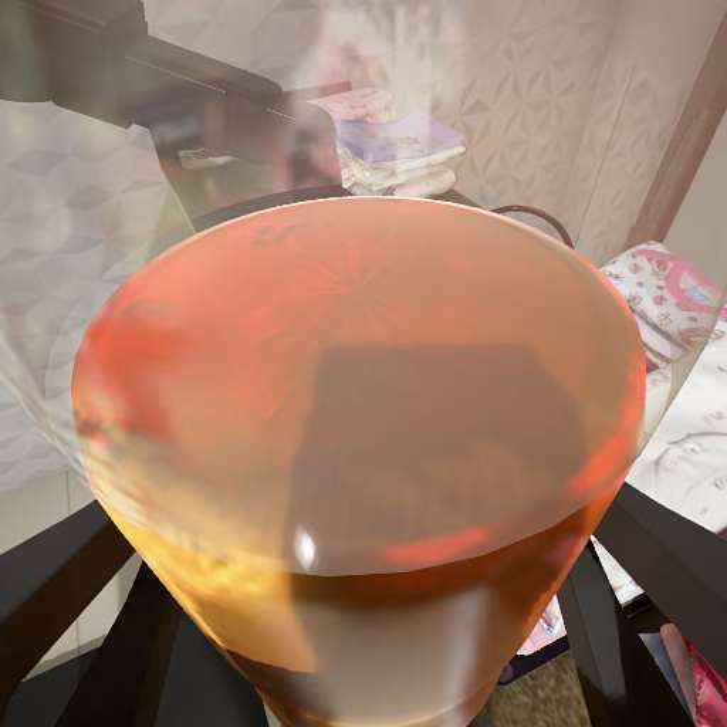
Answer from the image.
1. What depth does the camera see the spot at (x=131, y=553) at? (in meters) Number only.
0.078
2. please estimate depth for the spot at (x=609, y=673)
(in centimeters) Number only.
8.2
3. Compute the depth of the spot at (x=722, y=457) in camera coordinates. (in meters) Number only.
0.280
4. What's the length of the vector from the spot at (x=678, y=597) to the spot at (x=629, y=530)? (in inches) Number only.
0.4
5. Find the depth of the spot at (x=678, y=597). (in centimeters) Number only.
6.0
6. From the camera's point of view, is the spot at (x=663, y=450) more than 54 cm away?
no
